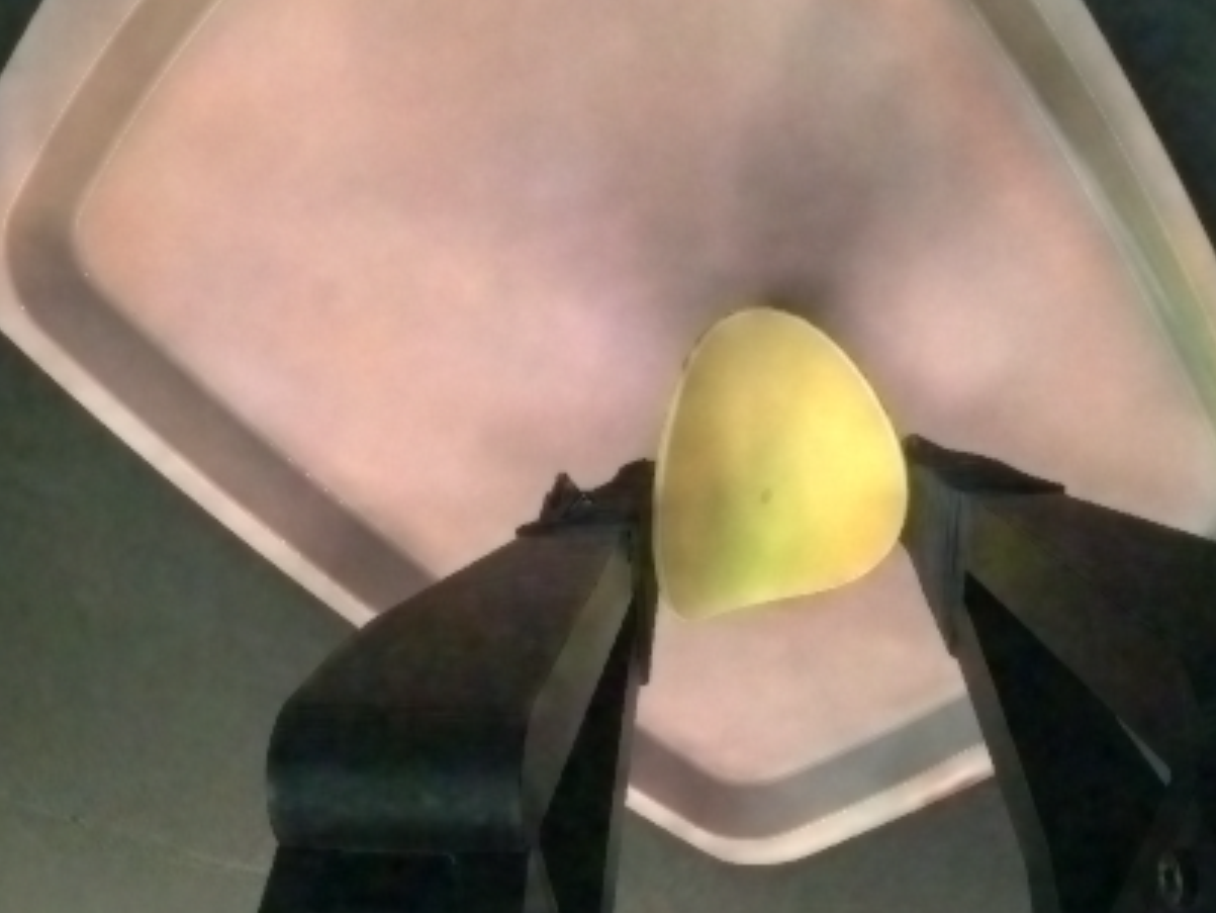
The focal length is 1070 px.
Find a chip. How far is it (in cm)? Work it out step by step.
Pixel: (768, 420)
Endpoints: (655, 479), (894, 423)
Size in pixels = √((894 − 655)² + (479 − 423)²) = 245 px
Physical size ≈ 3.1 cm
Depth = focal length × physical size / size in pixels = 1070 × 3.1 / 245 = 13.5 cm
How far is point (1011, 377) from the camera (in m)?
0.17
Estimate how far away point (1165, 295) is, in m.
0.16
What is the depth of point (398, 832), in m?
0.07
